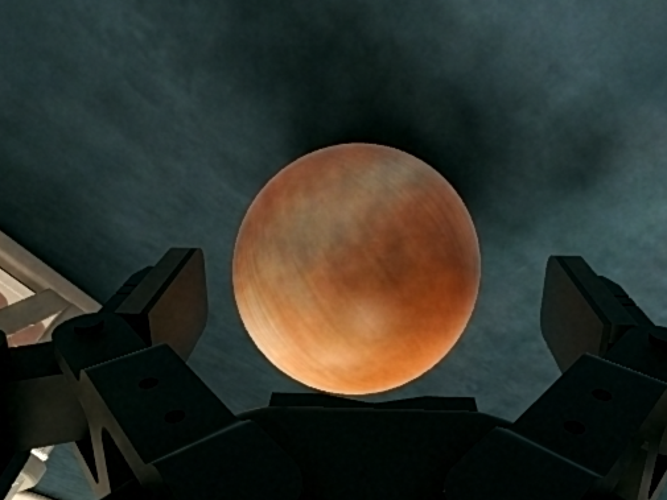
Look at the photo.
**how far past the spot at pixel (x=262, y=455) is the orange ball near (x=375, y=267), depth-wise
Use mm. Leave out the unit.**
54

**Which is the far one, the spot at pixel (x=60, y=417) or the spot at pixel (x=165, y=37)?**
spot at pixel (x=165, y=37)

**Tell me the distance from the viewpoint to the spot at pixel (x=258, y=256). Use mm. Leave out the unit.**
130

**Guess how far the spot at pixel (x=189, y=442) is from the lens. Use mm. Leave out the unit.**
71

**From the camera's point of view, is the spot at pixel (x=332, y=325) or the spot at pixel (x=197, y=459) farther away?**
spot at pixel (x=332, y=325)

